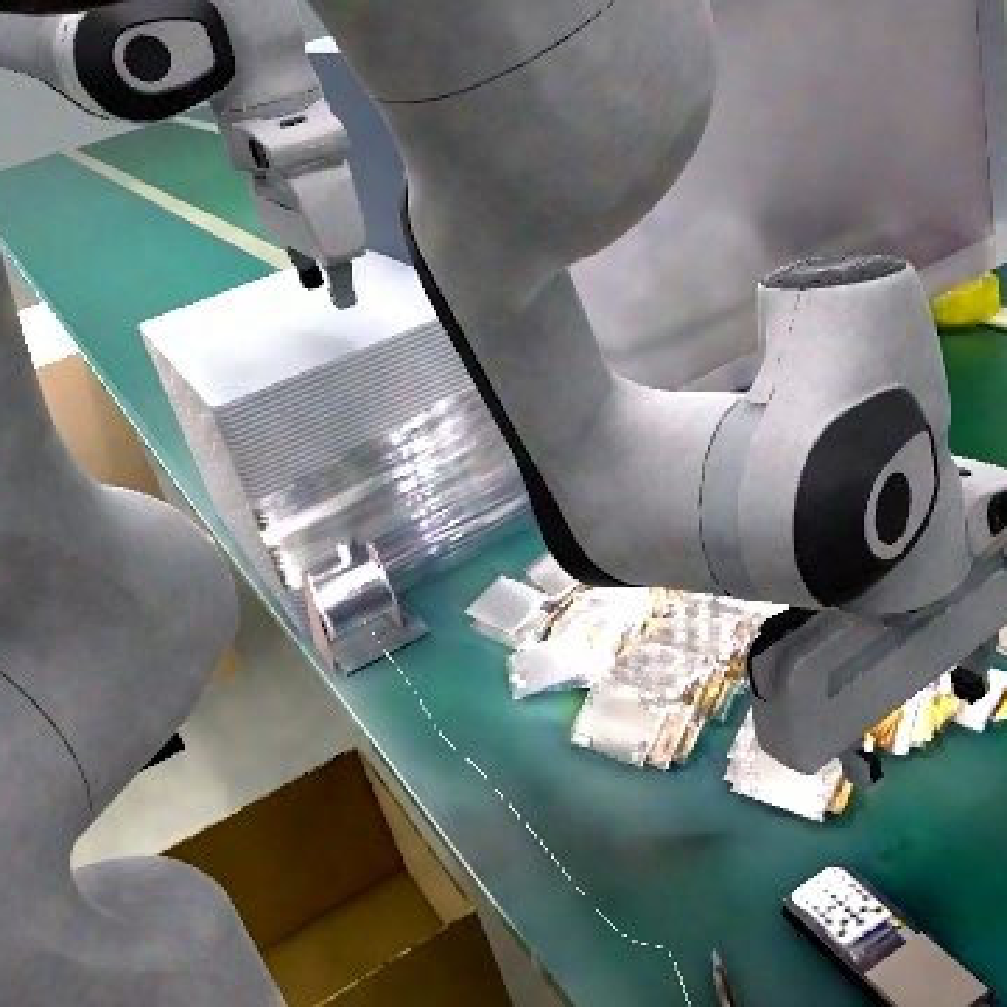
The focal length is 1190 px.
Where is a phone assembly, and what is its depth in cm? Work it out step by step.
Location: (902, 946)
Opposite edges: (858, 990), (915, 923)
Size in the image = √((915 − 858)² + (990 − 923)²) = 88 px
Real size ≈ 5.2 cm
Depth = focal length × real size / size in the image = 1190 × 5.2 / 88 = 70.3 cm
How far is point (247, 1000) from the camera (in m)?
0.50
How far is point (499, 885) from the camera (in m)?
0.79
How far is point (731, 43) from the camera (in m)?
1.12
